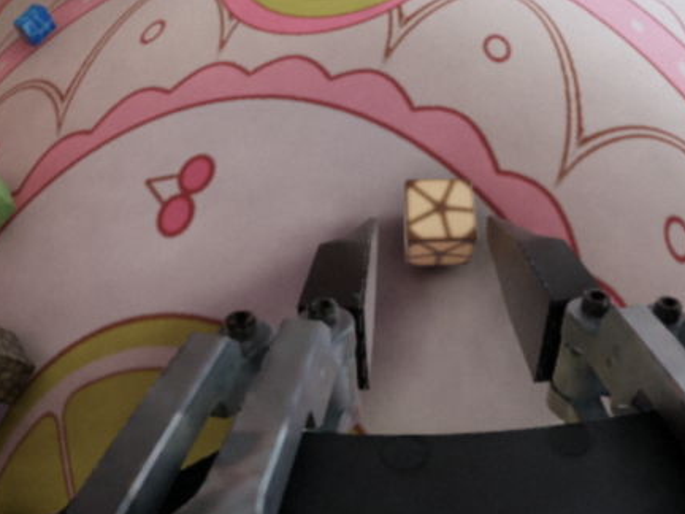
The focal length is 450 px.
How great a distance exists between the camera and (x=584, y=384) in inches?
2.71

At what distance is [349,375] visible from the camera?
0.074 metres

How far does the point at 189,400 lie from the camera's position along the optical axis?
4.8cm

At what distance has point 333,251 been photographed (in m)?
0.099

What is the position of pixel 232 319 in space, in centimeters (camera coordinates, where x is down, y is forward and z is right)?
(1.0, 7.0, -1.8)

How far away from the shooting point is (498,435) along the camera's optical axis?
0.157 feet

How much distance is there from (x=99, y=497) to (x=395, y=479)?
1.18 inches

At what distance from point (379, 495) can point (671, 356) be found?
0.039 m

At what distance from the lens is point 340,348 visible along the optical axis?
0.070 metres

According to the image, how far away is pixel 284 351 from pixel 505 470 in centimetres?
3.0

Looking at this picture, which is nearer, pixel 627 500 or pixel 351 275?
pixel 627 500

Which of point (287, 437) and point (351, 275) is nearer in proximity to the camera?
point (287, 437)

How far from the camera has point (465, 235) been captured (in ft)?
0.392

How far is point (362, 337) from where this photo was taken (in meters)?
0.082

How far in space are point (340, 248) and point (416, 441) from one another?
58 millimetres

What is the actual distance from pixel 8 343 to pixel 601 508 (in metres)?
0.174

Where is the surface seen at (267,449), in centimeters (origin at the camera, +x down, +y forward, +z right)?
(1.9, 4.2, -0.8)

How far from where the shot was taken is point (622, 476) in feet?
0.127

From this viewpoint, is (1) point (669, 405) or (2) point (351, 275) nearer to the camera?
(1) point (669, 405)

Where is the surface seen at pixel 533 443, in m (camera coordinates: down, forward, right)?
(0.022, 0.046, 0.021)
